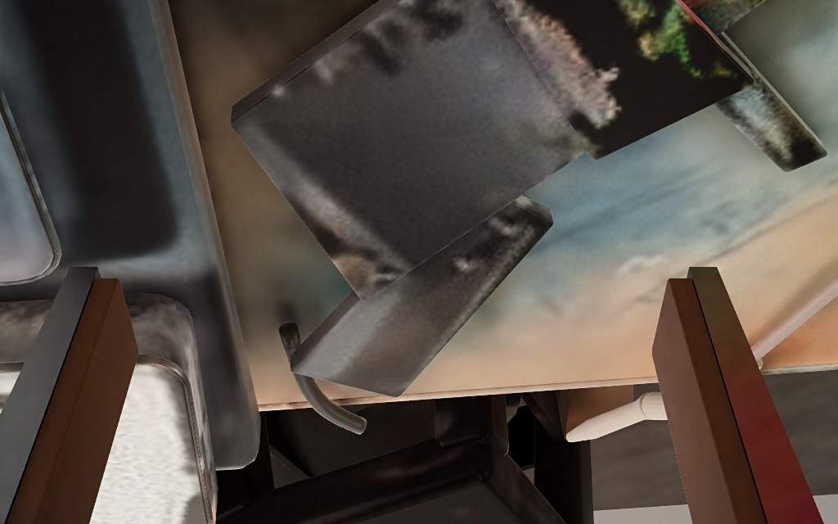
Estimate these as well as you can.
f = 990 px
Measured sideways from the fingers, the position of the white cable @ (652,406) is 6.9 centimetres right.
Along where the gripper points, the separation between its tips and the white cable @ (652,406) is 8.4 centimetres.
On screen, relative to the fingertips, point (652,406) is lower.
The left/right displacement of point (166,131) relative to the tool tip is 3.5 centimetres left.
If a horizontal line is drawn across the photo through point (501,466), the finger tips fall above it.
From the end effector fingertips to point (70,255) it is 6.3 centimetres.
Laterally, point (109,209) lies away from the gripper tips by 4.6 centimetres left.
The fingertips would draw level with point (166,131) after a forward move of 2.7 centimetres.
